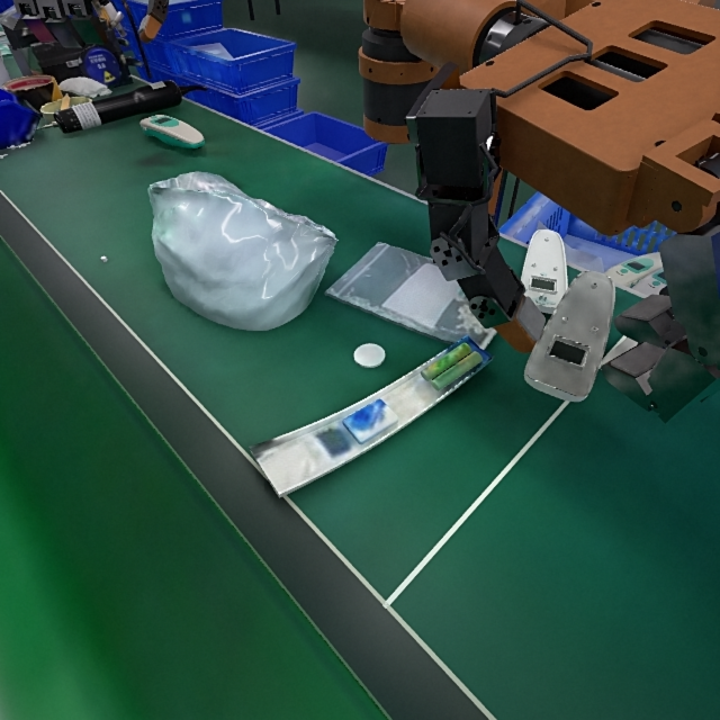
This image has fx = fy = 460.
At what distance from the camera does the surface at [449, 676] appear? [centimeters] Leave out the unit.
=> 23.0
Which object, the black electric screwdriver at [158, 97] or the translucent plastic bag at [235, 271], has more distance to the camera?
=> black electric screwdriver
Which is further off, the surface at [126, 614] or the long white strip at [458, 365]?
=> long white strip at [458, 365]
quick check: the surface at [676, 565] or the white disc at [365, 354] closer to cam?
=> surface at [676, 565]
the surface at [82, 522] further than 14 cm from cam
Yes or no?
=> Yes
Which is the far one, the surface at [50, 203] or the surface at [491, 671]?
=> surface at [50, 203]
